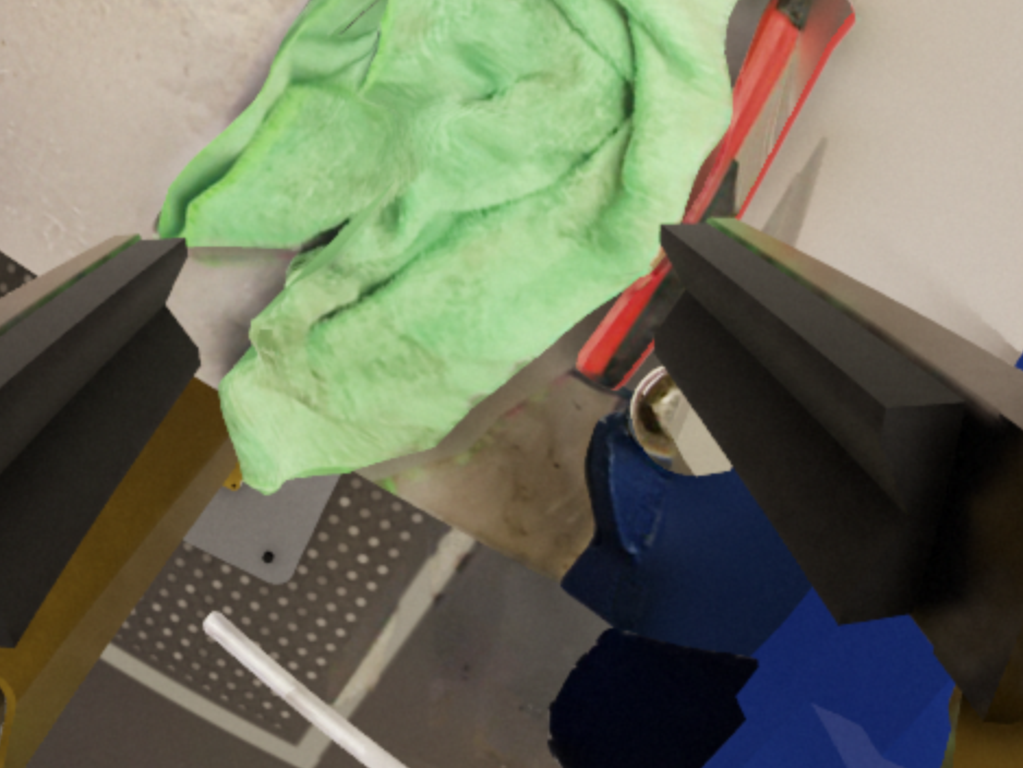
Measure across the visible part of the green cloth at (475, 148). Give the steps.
True size ≈ 13.9 cm
Edge pixels: (297, 18), (646, 274)
Size in the image = √((646 - 297)² + (274 - 18)²) = 433 px
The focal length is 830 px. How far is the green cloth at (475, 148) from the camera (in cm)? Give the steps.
Distance from the camera = focal length · true size / size in the image = 830 · 13.9 / 433 = 26.6 cm
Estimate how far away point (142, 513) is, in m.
0.688
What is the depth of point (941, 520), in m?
0.060
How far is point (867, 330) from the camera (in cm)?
7.3
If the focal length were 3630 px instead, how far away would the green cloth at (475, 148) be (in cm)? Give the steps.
Distance from the camera = focal length · true size / size in the image = 3630 · 13.9 / 433 = 116.5 cm
